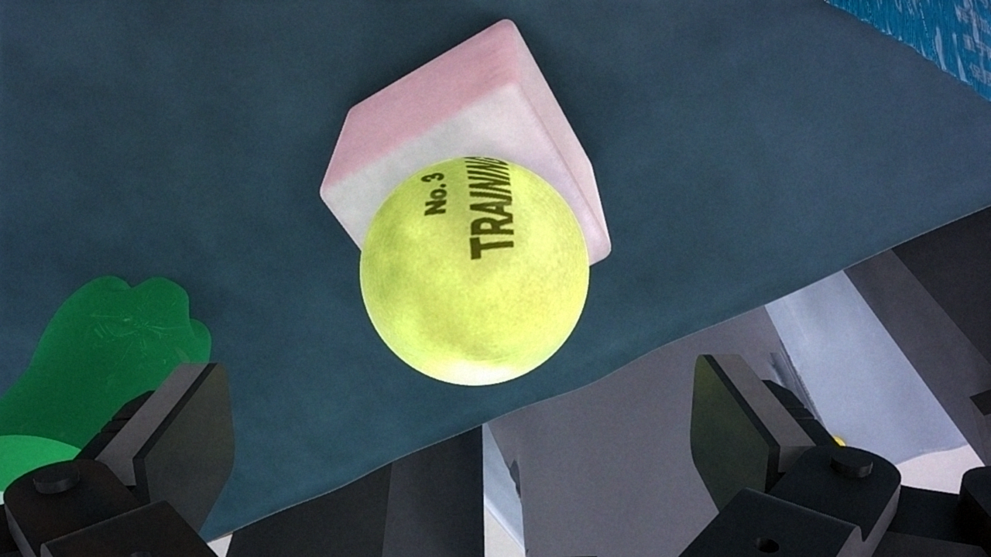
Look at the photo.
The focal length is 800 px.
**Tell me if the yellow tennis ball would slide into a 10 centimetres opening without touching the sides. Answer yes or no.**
Yes.

